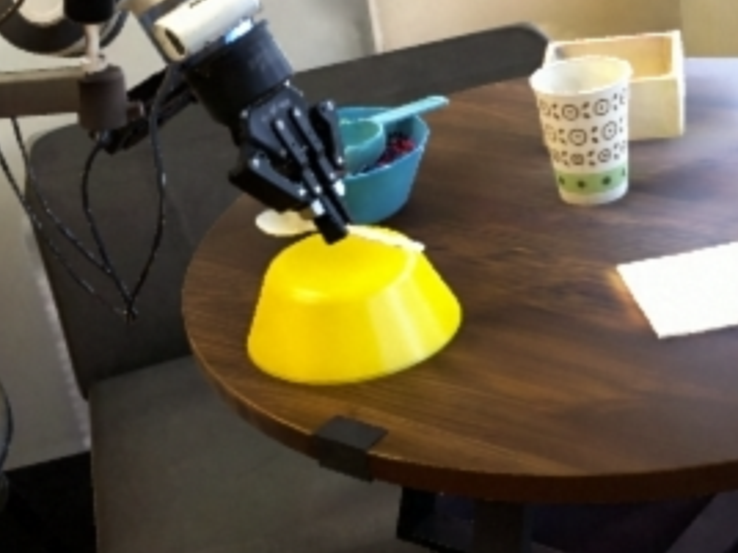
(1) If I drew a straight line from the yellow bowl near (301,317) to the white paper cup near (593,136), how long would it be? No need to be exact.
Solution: 0.3 meters
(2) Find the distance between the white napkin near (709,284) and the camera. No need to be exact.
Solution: 1.3 meters
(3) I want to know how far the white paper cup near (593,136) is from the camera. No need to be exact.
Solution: 1.4 meters
